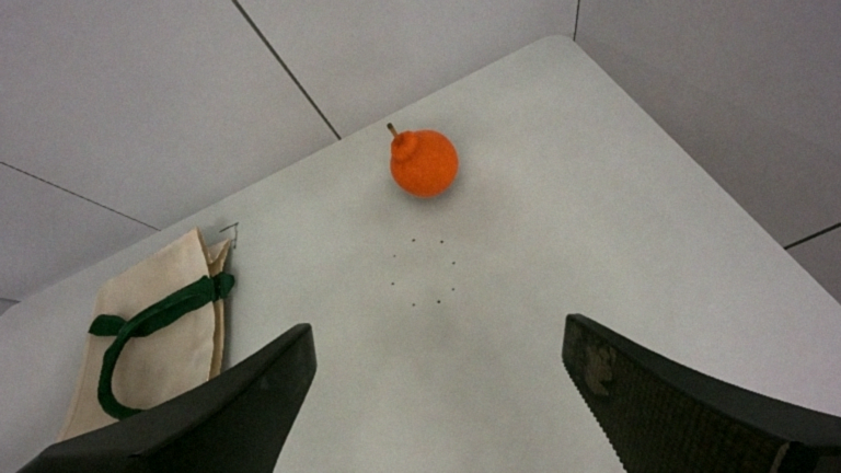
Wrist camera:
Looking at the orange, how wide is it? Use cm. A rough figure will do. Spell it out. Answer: eight centimetres
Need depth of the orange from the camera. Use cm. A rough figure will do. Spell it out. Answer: thirty-two centimetres
